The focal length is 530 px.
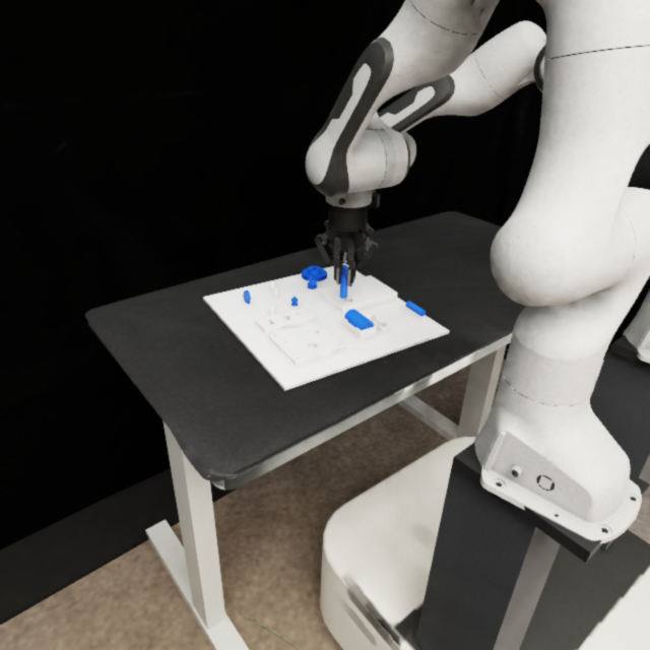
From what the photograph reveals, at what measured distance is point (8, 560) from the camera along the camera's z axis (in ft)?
4.877

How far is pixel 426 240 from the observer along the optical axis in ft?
5.050

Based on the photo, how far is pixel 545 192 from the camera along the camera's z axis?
54.0 centimetres

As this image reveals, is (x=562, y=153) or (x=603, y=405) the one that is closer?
(x=562, y=153)

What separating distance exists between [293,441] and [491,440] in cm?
28.8

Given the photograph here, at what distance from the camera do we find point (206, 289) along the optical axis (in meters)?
1.229

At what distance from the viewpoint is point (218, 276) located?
1.291 m

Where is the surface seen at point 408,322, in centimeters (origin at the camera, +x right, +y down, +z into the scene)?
(17.6, -0.5, 111.4)

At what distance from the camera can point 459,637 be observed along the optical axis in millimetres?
921

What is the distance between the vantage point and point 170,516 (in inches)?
64.15

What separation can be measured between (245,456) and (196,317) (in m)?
0.430

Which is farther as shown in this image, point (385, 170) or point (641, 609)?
point (641, 609)

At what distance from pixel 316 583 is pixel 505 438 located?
3.236 ft

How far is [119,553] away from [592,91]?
1578 mm

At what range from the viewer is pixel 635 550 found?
1240 millimetres

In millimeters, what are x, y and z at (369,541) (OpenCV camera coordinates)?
(103, 506, 1240)

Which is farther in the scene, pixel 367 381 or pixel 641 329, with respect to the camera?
pixel 641 329
